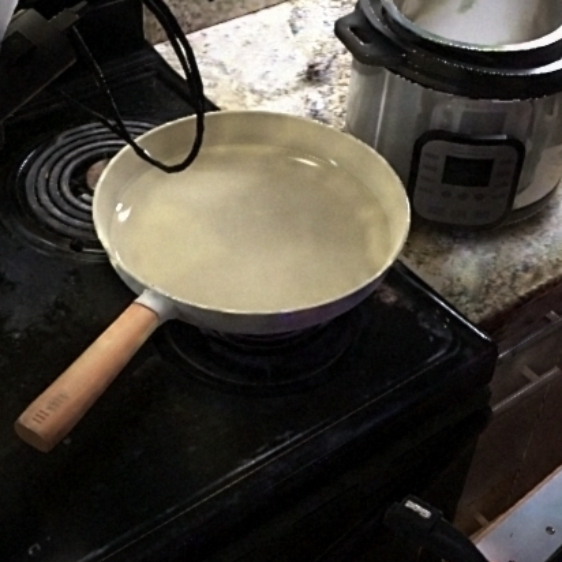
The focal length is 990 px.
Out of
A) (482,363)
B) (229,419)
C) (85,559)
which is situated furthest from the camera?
(482,363)

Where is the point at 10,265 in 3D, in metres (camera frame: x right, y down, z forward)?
(-0.252, -0.015, 0.914)

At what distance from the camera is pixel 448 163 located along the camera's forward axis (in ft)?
3.224

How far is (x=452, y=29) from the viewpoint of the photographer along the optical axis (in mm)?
1131

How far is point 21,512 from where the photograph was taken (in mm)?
730

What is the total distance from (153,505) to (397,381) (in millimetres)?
231

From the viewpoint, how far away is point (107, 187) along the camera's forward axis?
922mm

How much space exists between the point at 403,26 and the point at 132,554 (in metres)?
0.551

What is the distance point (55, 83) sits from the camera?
1.113m

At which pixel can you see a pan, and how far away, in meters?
[242,248], 0.907 meters

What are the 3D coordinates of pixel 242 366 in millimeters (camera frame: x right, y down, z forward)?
(-34, 75, 876)

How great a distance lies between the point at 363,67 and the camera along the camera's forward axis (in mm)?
1008

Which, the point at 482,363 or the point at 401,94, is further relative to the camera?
the point at 401,94

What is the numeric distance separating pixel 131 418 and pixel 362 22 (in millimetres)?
466

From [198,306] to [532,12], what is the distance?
536mm

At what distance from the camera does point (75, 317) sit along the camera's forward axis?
872 millimetres

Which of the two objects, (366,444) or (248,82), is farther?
(248,82)

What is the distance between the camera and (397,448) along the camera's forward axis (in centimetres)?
84.7
